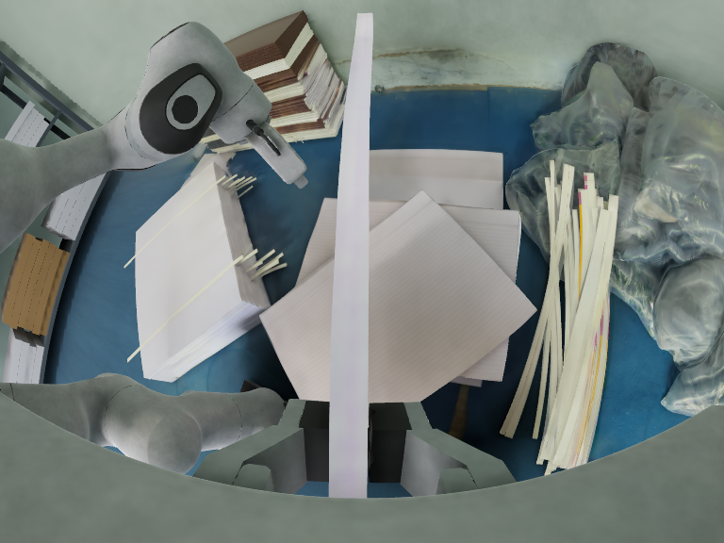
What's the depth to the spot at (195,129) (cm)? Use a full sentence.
Relative to the camera, the spot at (195,129) sits at a depth of 28.0 centimetres.

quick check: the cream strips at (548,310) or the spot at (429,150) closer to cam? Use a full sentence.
Between the cream strips at (548,310) and the spot at (429,150), the one more in the foreground is the cream strips at (548,310).

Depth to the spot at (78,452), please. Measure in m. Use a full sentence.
Seen from the camera, the spot at (78,452) lies at a depth of 0.030 metres.

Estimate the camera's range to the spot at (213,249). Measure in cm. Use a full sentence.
Seen from the camera, the spot at (213,249) lies at a depth of 73.5 centimetres.

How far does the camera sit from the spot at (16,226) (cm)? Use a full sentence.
Seen from the camera, the spot at (16,226) lies at a depth of 14.9 centimetres.

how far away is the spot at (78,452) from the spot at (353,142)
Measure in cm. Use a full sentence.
The Euclidean distance from the spot at (353,142) to the spot at (78,452) measures 10.1 centimetres.

